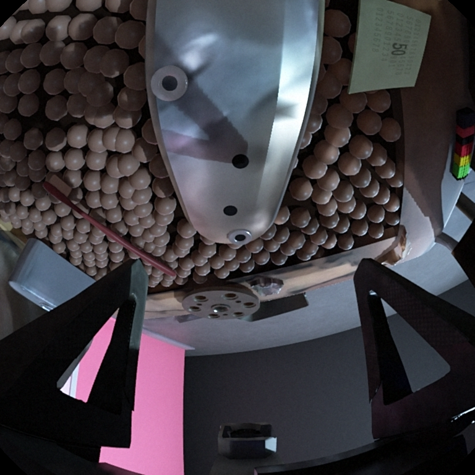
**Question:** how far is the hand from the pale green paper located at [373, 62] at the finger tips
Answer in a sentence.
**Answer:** The straight-line distance between the gripper tips and the pale green paper located at [373, 62] is 5.6 inches.

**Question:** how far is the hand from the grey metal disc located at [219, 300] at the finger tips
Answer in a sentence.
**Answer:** The straight-line distance between the gripper tips and the grey metal disc located at [219, 300] is 8.7 inches.

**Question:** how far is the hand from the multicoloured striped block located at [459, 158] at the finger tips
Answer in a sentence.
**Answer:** The straight-line distance between the gripper tips and the multicoloured striped block located at [459, 158] is 8.7 inches.

